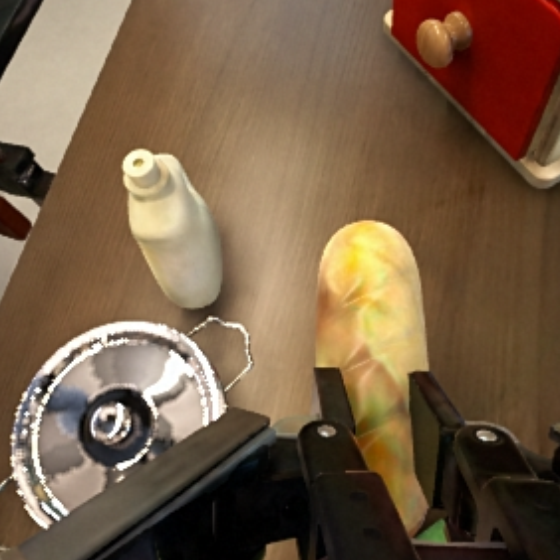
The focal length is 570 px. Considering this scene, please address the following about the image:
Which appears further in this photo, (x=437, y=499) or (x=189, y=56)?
(x=189, y=56)

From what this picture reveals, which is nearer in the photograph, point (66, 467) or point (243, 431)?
point (243, 431)

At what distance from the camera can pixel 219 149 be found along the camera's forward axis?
346 millimetres

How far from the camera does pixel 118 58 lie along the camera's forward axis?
0.388 m

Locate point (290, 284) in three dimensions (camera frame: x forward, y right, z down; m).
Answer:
(0.303, 0.005, 0.003)

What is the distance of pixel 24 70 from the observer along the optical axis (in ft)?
4.666

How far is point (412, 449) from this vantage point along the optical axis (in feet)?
0.504

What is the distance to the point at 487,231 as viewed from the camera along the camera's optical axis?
0.301 meters

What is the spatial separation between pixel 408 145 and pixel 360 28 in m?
0.096

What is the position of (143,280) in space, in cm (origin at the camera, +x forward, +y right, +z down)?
(31.6, -7.6, 0.1)

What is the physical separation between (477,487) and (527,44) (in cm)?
21.1

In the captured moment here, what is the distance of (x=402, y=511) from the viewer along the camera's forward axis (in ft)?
0.486

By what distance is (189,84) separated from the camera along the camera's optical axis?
0.370 m

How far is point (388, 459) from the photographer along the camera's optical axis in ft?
0.495

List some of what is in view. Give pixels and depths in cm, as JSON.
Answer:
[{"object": "cream detergent bottle", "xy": [171, 213], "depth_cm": 24.1}]

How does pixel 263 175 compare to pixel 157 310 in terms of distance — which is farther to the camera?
pixel 263 175

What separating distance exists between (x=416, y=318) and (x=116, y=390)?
5.83 inches

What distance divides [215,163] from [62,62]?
4.176 feet
